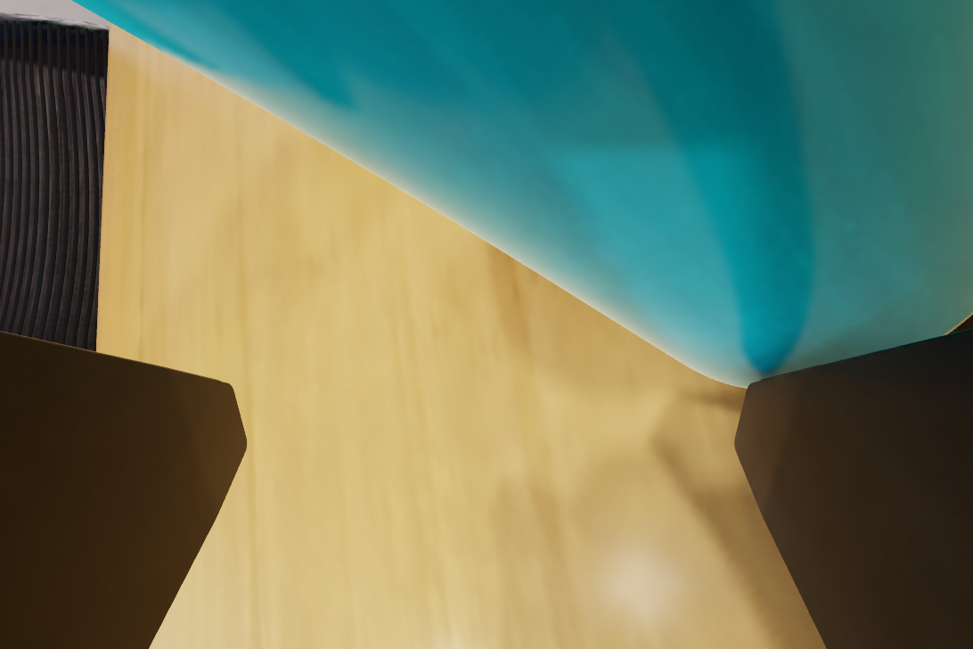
Operator check: the surface at (724, 439) left or right of TCP?
=> Right.
The surface at (367, 374), left or right of the fingertips, and how much?
=> Roughly 0.043 m to the left.
Please report the distance between the fingertips and the surface at (219, 111).
=> The surface at (219, 111) is 0.344 m away.
